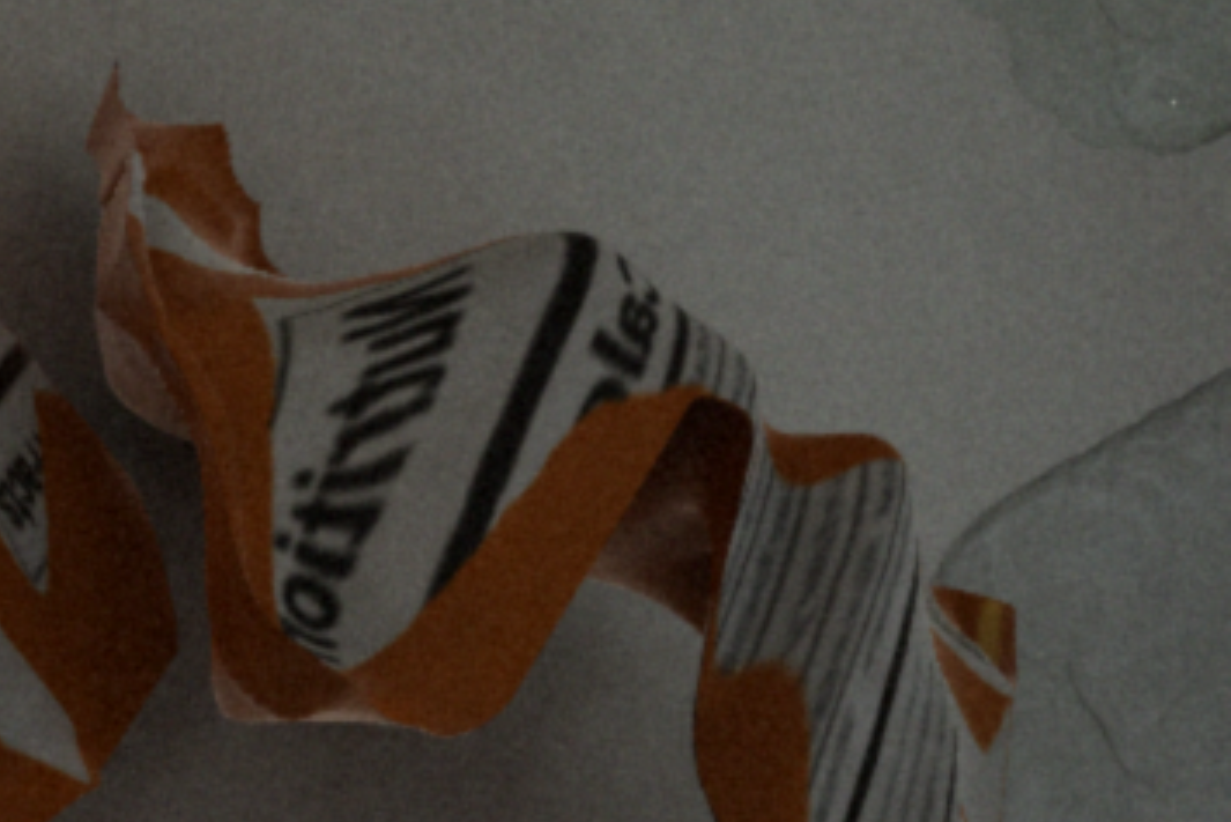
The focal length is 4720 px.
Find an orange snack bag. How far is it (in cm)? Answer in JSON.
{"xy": [341, 411], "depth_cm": 47.6}
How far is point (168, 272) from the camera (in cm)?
49.8
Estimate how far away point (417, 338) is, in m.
0.484
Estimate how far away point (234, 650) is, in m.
0.451
